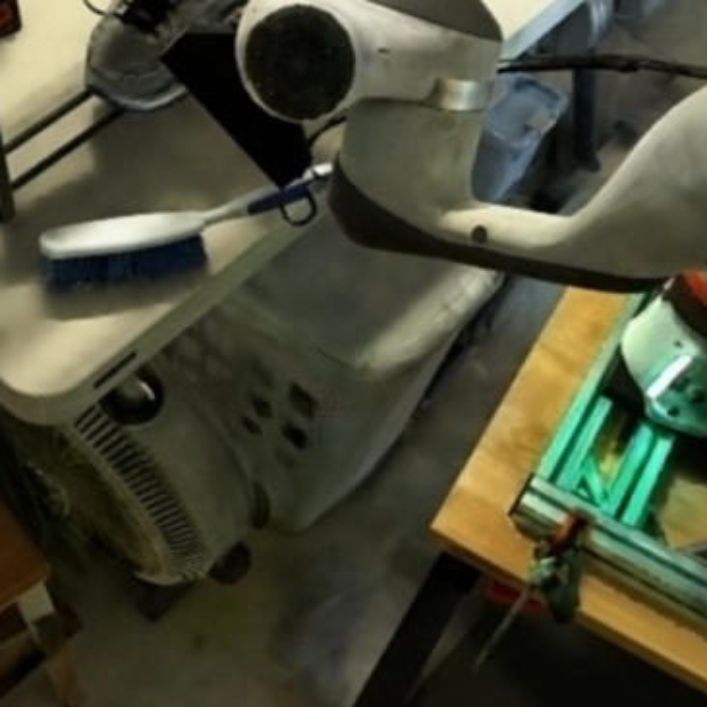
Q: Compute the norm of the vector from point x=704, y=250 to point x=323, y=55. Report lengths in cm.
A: 25.6 cm
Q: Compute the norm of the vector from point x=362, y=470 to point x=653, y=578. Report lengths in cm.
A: 83.6 cm
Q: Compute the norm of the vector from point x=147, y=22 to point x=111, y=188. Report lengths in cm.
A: 16.8 cm
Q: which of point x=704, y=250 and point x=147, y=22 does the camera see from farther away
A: point x=147, y=22
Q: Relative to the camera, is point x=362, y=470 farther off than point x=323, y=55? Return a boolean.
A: true
